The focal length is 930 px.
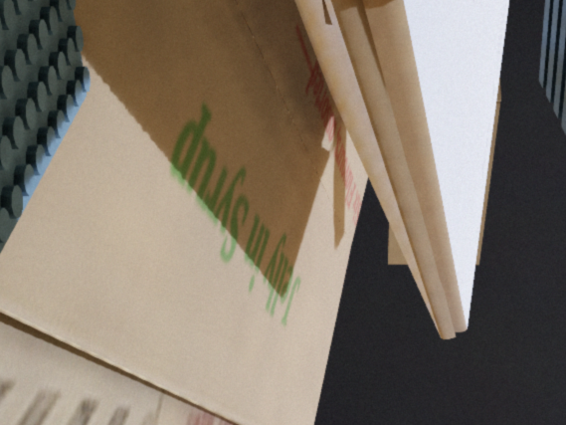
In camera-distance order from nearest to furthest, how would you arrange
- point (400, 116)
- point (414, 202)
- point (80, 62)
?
point (80, 62) → point (400, 116) → point (414, 202)

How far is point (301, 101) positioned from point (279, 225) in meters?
0.045

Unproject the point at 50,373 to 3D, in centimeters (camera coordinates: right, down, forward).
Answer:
(-5.2, 3.6, 21.4)

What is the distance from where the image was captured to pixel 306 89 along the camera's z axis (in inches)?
13.26

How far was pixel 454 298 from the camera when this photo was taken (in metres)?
0.277

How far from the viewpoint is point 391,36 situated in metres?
0.130

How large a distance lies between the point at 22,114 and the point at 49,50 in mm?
14

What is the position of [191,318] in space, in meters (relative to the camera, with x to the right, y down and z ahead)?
(-0.025, 0.029, 0.259)

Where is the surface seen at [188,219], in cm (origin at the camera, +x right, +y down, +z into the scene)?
(-2.4, 0.2, 24.3)

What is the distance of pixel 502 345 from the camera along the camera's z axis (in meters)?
1.129

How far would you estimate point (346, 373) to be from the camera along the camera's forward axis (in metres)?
1.169

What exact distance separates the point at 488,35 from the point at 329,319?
204mm

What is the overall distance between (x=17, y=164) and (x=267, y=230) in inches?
8.92

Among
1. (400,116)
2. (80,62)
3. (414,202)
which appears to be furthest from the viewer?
(414,202)

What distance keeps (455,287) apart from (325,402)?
0.927 m

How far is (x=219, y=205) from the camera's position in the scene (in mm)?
265

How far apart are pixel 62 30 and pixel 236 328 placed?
20.3 cm

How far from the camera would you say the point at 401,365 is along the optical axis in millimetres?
1154

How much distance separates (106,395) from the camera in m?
0.242

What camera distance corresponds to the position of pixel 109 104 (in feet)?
0.619

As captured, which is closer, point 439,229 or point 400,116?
point 400,116

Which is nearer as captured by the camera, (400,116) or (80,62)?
(80,62)

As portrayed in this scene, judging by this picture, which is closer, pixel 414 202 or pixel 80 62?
pixel 80 62
